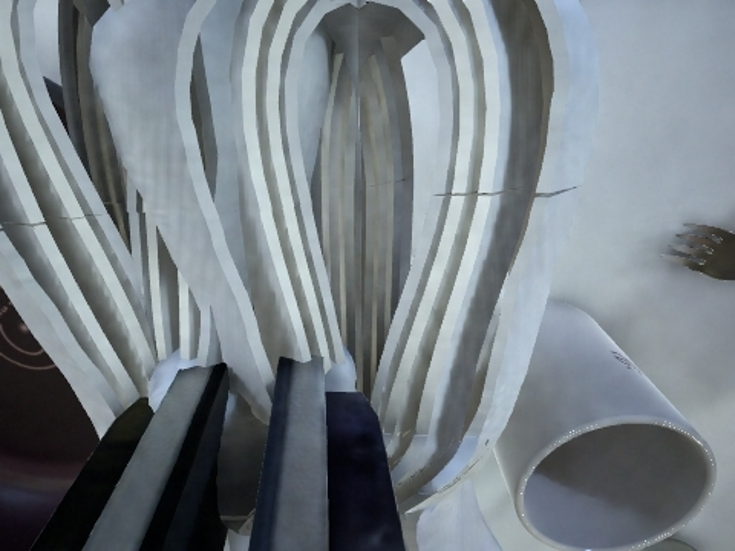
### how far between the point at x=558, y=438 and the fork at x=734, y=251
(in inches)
6.3 inches.

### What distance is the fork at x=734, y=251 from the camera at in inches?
11.0 inches.

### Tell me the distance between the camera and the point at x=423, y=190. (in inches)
10.1 inches.

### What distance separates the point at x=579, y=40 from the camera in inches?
2.2 inches.

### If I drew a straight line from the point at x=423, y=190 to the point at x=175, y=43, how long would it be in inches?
8.5 inches.

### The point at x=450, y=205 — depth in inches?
2.4 inches.

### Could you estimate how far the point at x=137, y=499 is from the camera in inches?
1.7 inches.

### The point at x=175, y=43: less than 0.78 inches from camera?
No.

